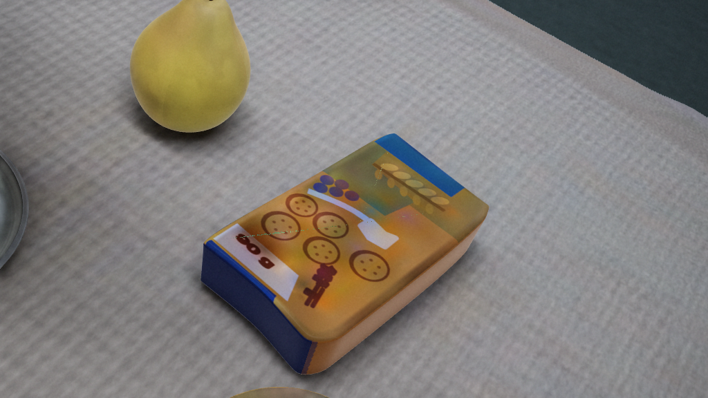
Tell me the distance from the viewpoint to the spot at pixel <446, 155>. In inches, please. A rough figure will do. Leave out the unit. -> 25
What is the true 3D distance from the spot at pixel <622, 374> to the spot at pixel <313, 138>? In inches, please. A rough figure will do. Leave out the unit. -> 9
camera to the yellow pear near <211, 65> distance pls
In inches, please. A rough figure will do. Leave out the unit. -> 21
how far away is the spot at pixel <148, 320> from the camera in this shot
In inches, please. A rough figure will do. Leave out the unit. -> 19
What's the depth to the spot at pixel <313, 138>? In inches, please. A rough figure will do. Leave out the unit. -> 24
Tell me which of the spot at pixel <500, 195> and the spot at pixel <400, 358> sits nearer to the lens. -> spot at pixel <400, 358>
